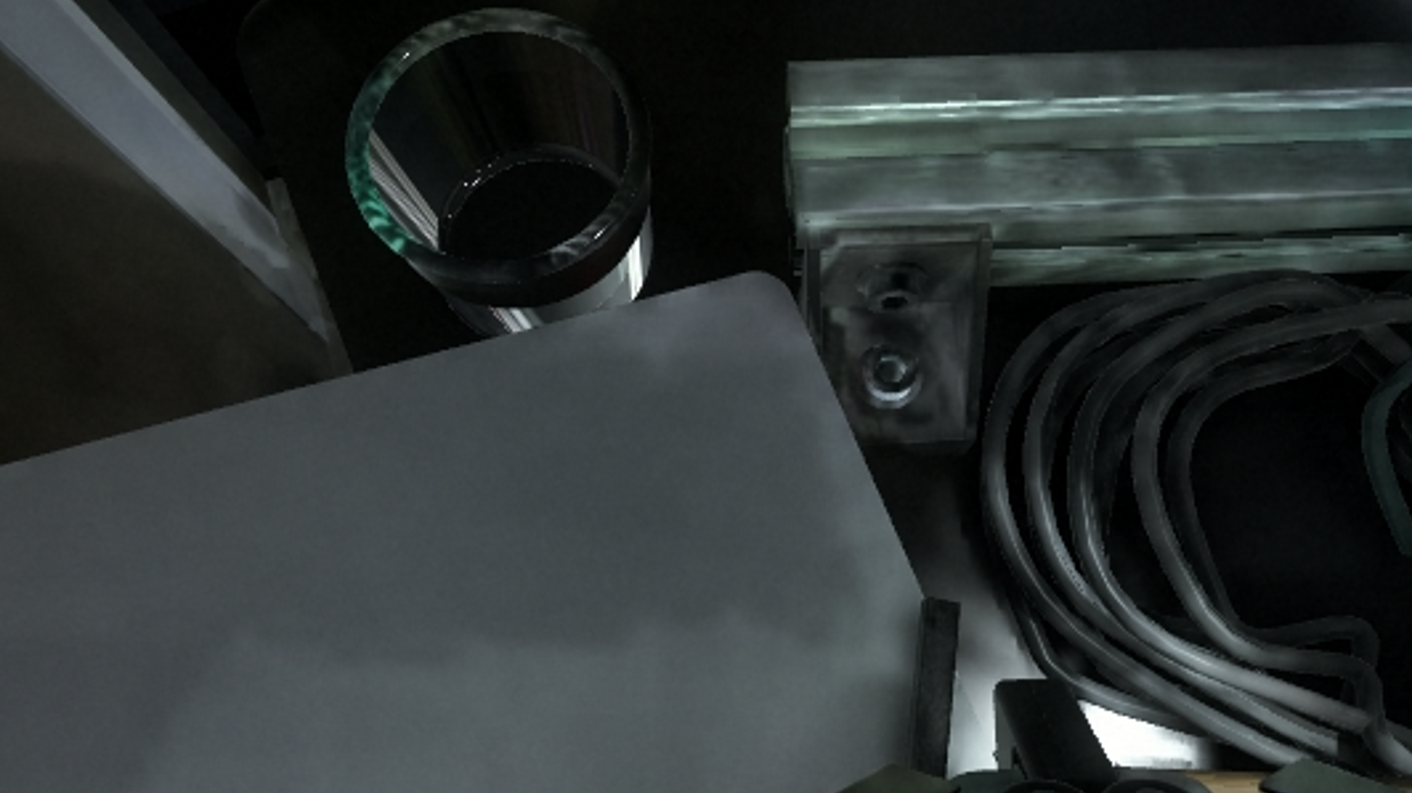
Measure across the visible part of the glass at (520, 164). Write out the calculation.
Actual size: about 6.2 cm
Edges: (358, 206), (649, 131)
Apparent size = sqrt((649 - 358)^2 + (206 - 131)^2) = 301 px
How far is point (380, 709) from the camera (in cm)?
18.2
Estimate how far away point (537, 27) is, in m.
0.22
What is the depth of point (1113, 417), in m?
0.24
